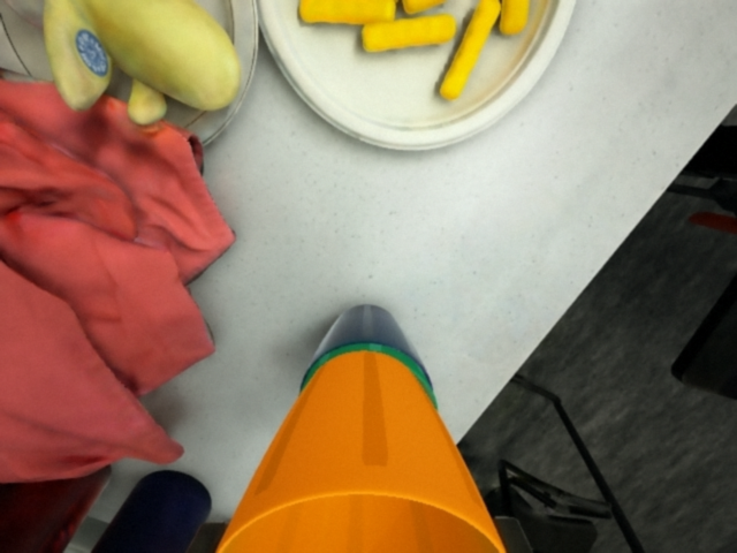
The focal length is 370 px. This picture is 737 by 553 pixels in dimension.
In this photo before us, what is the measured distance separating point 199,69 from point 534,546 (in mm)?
1279

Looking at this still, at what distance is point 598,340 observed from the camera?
1.290 metres

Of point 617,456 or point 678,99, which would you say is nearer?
point 678,99

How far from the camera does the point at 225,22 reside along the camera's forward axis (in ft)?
0.712

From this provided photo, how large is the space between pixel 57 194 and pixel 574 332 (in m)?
1.407

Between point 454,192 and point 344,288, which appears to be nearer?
point 454,192

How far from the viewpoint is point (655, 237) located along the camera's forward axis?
116.6 cm

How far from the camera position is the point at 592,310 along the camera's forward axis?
125.1 centimetres

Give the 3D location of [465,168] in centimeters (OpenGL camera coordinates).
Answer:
(6.5, 7.2, -24.9)

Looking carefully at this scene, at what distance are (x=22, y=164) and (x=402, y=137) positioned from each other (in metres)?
0.207

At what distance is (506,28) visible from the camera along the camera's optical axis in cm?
21.2

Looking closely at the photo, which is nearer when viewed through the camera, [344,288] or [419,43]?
[419,43]

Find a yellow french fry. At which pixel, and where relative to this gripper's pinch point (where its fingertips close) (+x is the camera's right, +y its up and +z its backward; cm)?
[373,36], offset (0.5, 21.2, -9.2)

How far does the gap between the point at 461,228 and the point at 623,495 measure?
1.874m

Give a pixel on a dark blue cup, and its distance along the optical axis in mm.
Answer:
(371, 328), 222 mm

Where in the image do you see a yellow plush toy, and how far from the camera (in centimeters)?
(150,35), 16.7 centimeters

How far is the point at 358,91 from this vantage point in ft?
0.751

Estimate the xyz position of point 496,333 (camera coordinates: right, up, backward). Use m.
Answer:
(0.101, -0.045, -0.293)

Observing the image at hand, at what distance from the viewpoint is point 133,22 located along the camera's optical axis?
16.5 cm

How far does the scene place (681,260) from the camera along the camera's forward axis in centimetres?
119.3
